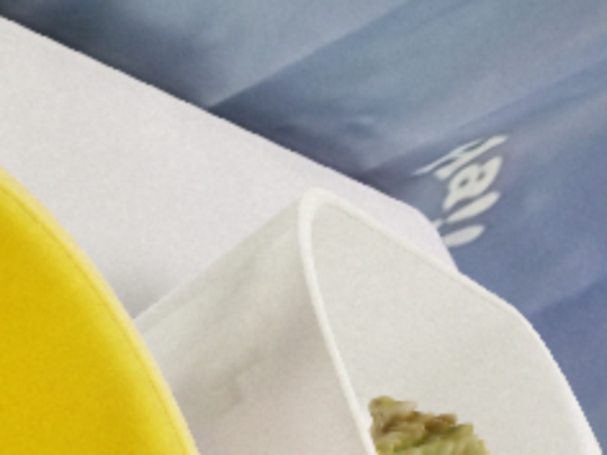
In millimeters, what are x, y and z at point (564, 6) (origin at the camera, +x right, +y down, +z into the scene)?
(91, -77, 684)

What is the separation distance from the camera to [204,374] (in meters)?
0.414

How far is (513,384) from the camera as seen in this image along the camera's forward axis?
616 mm

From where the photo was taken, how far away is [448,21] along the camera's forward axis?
0.660 m

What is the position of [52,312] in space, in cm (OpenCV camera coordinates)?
(-3.7, 1.3, 29.4)

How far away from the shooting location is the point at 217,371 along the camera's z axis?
16.24 inches

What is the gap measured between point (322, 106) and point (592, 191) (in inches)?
9.59

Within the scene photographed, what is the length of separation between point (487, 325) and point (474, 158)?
0.837 feet

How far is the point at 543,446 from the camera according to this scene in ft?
2.040

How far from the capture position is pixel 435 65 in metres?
0.697

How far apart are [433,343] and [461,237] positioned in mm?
330

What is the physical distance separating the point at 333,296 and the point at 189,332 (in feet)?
0.293

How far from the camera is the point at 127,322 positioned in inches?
11.68

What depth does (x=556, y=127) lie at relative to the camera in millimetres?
840

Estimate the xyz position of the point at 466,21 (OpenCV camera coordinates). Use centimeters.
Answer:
(5.5, -7.0, 66.6)

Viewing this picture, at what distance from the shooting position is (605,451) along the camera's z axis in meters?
0.947
